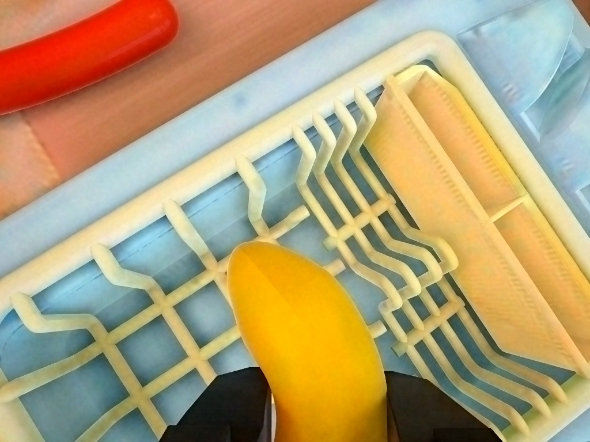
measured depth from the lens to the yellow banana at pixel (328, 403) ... 4.6 in
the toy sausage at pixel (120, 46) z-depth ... 9.0 in
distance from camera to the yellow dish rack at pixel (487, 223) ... 6.5 in
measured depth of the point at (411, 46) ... 6.6 in
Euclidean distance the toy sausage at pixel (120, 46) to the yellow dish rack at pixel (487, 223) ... 6.7 in
